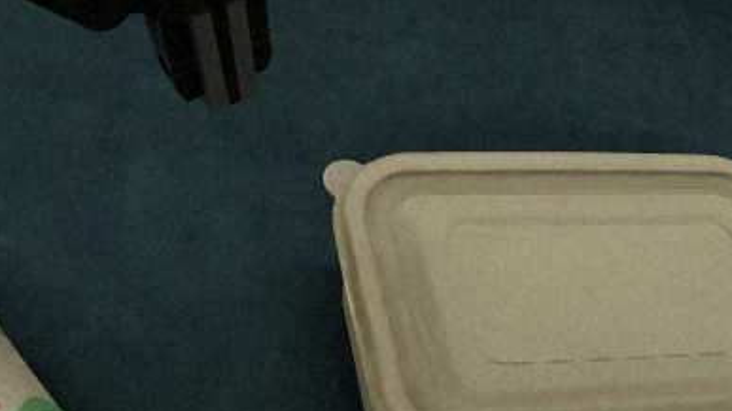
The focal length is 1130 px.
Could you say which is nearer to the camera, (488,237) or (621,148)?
(488,237)

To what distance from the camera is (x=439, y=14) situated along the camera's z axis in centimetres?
54.6

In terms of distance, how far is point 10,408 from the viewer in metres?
0.338

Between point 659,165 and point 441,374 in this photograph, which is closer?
point 441,374

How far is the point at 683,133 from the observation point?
53.7 cm

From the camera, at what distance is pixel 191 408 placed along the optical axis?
1.285ft

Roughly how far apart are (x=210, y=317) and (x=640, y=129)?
0.759 ft

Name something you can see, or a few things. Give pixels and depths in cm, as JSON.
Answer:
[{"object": "beige rectangular container lid", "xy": [545, 260], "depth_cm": 39.0}]

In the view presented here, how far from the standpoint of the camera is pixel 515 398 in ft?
1.162

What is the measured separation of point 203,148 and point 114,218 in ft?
0.168

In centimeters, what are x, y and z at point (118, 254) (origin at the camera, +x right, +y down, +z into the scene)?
(-9.2, 1.8, 42.2)

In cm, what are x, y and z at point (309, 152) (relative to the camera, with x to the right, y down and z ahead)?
(-2.4, -2.2, 47.5)

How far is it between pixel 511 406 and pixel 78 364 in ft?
0.494

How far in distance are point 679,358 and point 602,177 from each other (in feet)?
0.267

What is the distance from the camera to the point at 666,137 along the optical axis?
533 millimetres

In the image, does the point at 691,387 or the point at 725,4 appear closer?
the point at 691,387

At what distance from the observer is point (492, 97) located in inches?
20.50

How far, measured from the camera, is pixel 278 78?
496 mm
